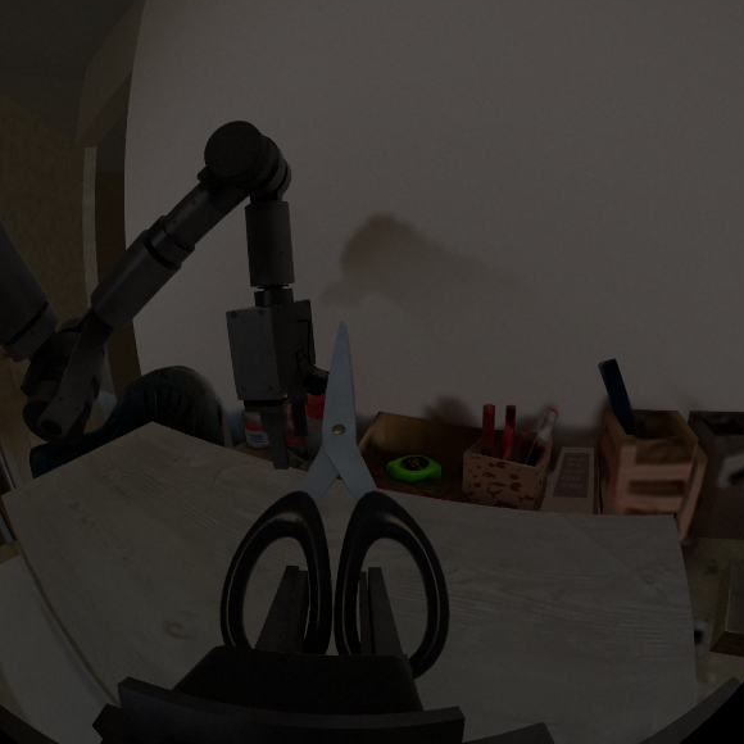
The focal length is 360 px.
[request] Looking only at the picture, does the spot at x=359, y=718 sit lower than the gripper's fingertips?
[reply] Yes.
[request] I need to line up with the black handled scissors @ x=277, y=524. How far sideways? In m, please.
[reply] About 0.020 m left.
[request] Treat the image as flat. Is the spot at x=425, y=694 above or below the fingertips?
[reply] The spot at x=425, y=694 appears below the fingertips in the image.
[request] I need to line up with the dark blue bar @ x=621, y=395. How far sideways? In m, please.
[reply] About 0.295 m right.
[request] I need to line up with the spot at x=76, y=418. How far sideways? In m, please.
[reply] About 0.264 m left.
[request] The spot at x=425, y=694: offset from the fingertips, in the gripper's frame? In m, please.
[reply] The gripper should go 0.050 m right, 0.128 m down and 0.035 m forward.
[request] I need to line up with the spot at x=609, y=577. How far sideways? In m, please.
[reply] About 0.200 m right.
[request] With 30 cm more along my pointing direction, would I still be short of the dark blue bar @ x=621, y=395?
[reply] No
